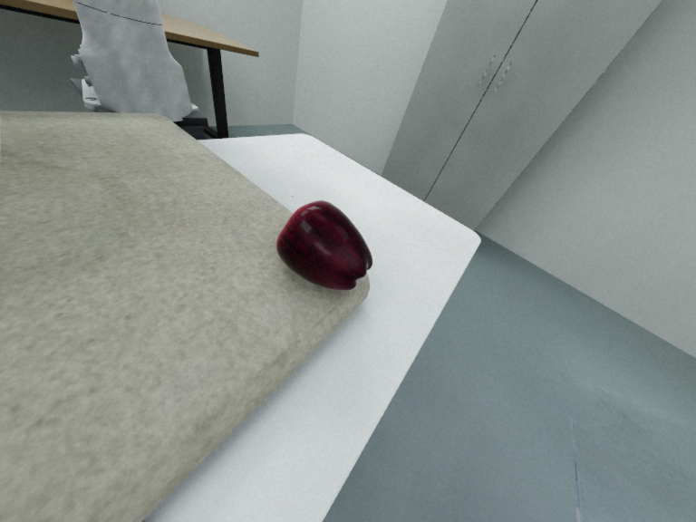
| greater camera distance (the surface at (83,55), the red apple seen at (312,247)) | the surface at (83,55) |
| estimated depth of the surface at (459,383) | 40 in |
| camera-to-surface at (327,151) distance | 23 in |
